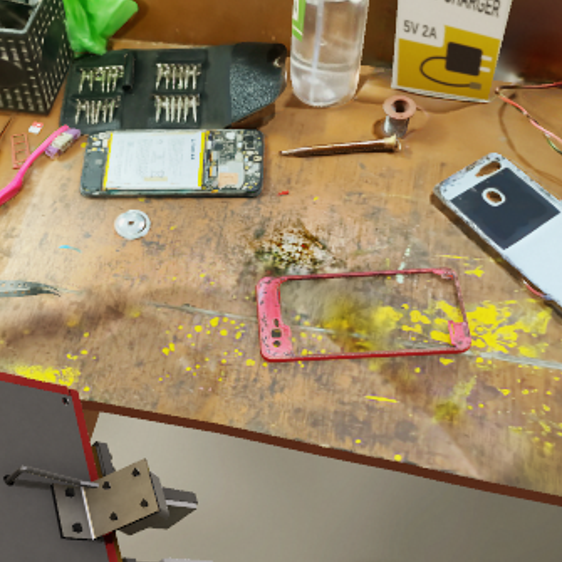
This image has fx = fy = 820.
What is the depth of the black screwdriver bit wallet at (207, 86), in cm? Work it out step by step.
Actual size ≈ 20.8 cm
Edges: (64, 94), (286, 83)
Apparent size = √((286 − 64)² + (94 − 83)²) = 222 px
Distance = focal length × actual size ÷ apparent size = 820 × 20.8 ÷ 222 = 76.8 cm
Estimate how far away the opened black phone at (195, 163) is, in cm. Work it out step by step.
Actual size ≈ 15.7 cm
Edges: (82, 163), (263, 163)
Apparent size = 263 − 82 = 181 px
Distance = focal length × actual size ÷ apparent size = 820 × 15.7 ÷ 181 = 71.1 cm
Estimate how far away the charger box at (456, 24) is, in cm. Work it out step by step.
Actual size ≈ 8.4 cm
Edges: (397, 17), (504, 31)
Apparent size = √((504 − 397)² + (31 − 17)²) = 108 px
Distance = focal length × actual size ÷ apparent size = 820 × 8.4 ÷ 108 = 63.8 cm
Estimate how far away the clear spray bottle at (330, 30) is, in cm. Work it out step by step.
Actual size ≈ 5.9 cm
Edges: (292, 28), (363, 32)
Apparent size = √((363 − 292)² + (32 − 28)²) = 71 px
Distance = focal length × actual size ÷ apparent size = 820 × 5.9 ÷ 71 = 68.1 cm
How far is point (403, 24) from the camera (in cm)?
67.1
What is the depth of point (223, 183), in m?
0.695
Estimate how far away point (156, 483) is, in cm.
39.0
